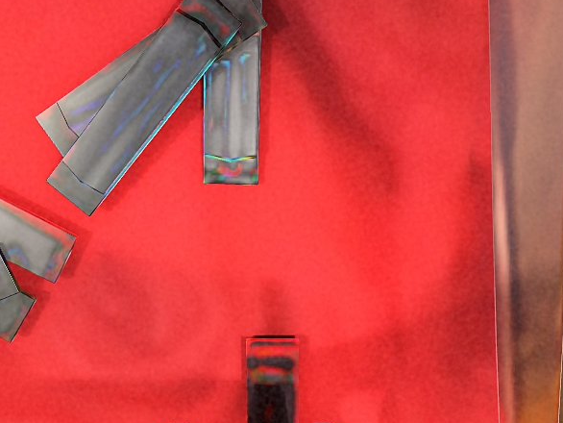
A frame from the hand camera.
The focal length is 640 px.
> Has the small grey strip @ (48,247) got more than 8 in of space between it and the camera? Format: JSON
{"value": false}
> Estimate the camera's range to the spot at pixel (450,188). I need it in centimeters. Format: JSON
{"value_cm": 11.8}
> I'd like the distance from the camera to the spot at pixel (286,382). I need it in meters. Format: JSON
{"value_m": 0.121}
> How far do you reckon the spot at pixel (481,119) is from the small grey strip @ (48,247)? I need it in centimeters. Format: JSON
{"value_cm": 8.2}
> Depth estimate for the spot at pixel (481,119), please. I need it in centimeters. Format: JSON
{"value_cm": 11.6}
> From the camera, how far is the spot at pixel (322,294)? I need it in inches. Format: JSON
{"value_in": 4.8}
